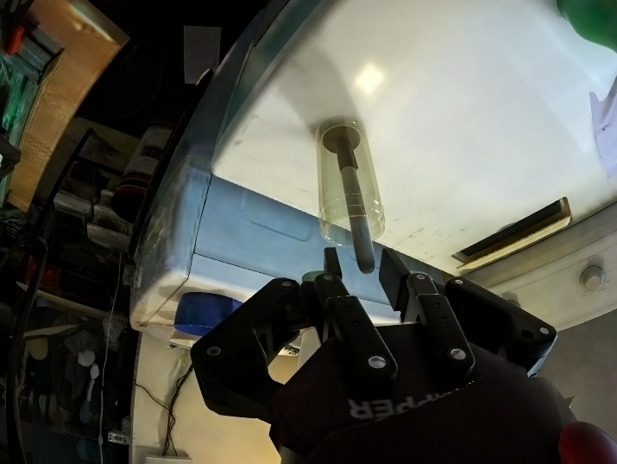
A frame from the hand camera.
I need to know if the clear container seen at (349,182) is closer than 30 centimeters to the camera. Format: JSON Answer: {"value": true}
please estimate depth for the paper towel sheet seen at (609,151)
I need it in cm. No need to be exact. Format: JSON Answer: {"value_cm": 21}
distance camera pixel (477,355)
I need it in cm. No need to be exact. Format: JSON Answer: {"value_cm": 8}
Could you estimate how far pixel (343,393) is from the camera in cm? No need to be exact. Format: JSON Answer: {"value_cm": 7}
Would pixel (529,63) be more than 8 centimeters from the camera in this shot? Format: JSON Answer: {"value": true}
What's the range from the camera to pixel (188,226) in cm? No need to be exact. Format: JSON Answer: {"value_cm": 35}
